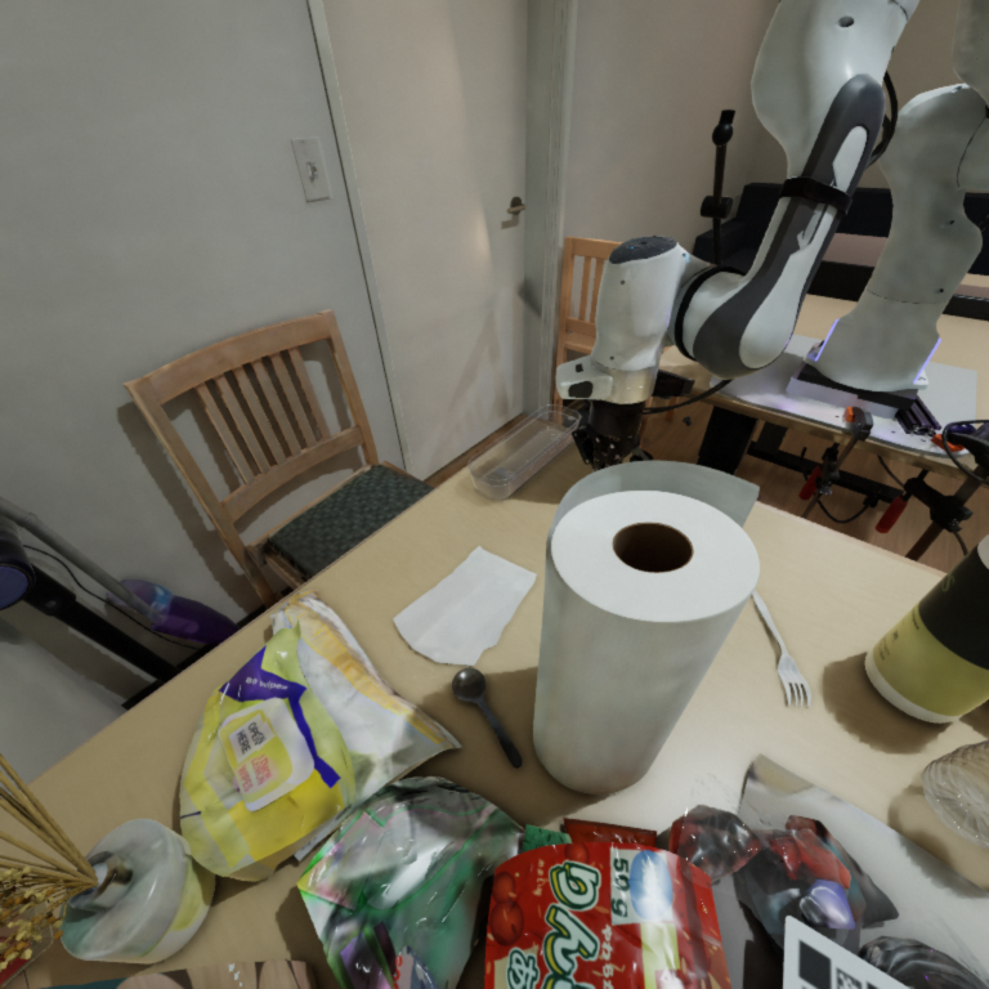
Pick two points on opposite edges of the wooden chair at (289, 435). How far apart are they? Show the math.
True size ~ 47.4 cm
Edges: (195, 496), (359, 391)
Size in pixels = sqrt((359 - 195)**2 + (496 - 391)**2) = 195 px
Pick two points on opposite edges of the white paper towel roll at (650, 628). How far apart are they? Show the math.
True size ~ 10.7 cm
Edges: (542, 621), (728, 634)
Size in pixels = sqrt((728 - 542)**2 + (634 - 621)**2) = 186 px
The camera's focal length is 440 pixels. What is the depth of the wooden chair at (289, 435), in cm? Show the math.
Depth = focal length * true size / size in pixels = 440 * 47.4 / 195 = 107.0 cm
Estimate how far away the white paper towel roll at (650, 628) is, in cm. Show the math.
Depth = focal length * true size / size in pixels = 440 * 10.7 / 186 = 25.3 cm
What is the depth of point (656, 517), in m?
0.28
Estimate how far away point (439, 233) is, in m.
1.48
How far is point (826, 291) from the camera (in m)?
1.25
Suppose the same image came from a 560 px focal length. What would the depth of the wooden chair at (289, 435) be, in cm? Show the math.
Depth = focal length * true size / size in pixels = 560 * 47.4 / 195 = 136.1 cm
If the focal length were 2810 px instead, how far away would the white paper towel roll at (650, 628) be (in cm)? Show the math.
Depth = focal length * true size / size in pixels = 2810 * 10.7 / 186 = 161.7 cm
